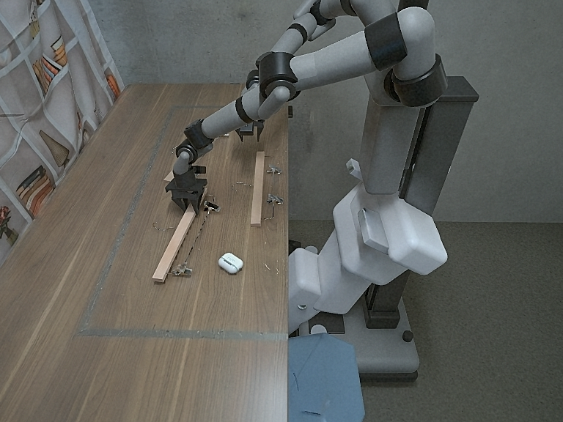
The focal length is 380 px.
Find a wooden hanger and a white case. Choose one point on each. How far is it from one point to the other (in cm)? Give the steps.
Wooden hanger: pixel (257, 199), depth ≈ 114.1 cm
White case: pixel (226, 263), depth ≈ 95.5 cm
Difference in the image plane ≈ 17.9 cm
Depth difference = 114.1 − 95.5 = 18.6 cm
Distance = √(difference in the image plane² + depth difference²) = √(17.9² + 18.6²) = 25.8 cm
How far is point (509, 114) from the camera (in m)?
1.830
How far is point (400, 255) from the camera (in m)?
1.037
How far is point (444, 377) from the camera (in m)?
1.626
